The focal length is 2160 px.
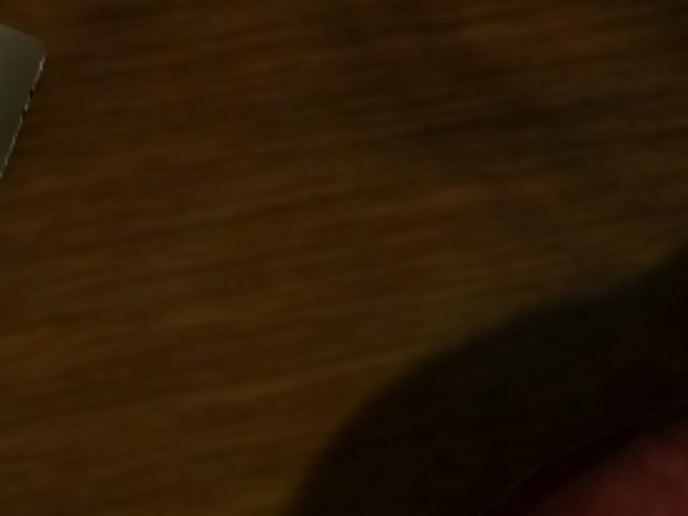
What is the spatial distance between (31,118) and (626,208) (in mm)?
80

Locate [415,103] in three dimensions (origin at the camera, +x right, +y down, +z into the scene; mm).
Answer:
(10, -21, 295)

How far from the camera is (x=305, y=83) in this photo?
293mm

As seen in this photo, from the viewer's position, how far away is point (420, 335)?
0.905 ft

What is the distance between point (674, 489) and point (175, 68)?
3.79 inches

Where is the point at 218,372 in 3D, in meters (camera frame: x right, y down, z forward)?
(-0.016, 0.014, 0.268)

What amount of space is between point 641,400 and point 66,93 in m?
0.085

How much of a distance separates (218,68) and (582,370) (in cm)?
6.3

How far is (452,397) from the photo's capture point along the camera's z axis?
27.2 centimetres

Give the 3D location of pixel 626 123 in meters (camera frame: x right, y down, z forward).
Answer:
(0.038, -0.018, 0.299)

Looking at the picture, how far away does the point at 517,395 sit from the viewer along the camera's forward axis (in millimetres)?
274

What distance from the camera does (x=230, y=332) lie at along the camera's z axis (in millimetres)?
271

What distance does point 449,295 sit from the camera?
0.918 ft

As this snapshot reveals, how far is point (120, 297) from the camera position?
0.271 metres

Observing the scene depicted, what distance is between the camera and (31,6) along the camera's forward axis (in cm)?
29.2

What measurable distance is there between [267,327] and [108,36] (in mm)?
49

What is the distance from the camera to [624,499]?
230 mm
